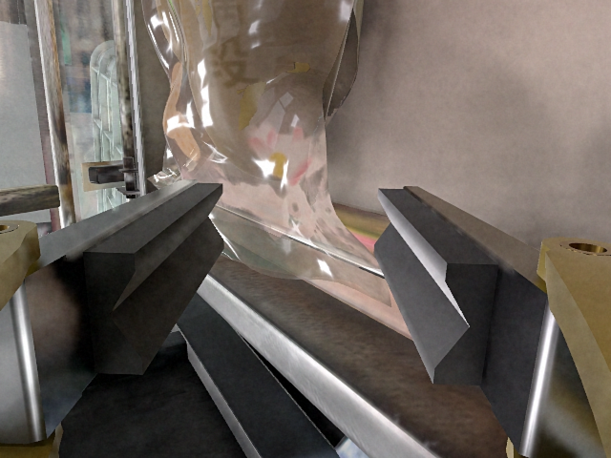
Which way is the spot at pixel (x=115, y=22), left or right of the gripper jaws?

left

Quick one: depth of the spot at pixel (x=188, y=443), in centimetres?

24.3

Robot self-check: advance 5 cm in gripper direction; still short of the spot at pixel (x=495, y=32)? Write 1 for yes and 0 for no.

0

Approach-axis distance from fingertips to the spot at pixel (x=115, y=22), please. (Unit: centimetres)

27.6

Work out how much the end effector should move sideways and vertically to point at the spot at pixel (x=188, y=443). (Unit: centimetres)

left 6.4, then down 14.6

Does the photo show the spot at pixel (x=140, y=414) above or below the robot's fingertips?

below

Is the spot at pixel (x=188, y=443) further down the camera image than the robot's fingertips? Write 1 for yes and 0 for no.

1

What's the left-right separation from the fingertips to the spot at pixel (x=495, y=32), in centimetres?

right 6.1

